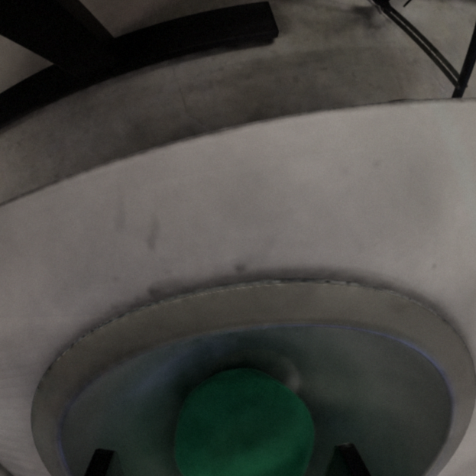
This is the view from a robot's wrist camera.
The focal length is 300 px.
remaining stroke from the jaw tips to the point at x=357, y=399:
1.0 in
move to the point at x=358, y=360 in tool frame:
right: 2.3 in, then up: 1.0 in, then forward: 0.9 in
end effector advance needed to reach the point at x=121, y=386:
0.7 in
TCP centering move for the point at x=121, y=386:
left: 1.6 in, then up: 0.7 in
sideways alignment to the point at x=357, y=399:
right: 2.6 in
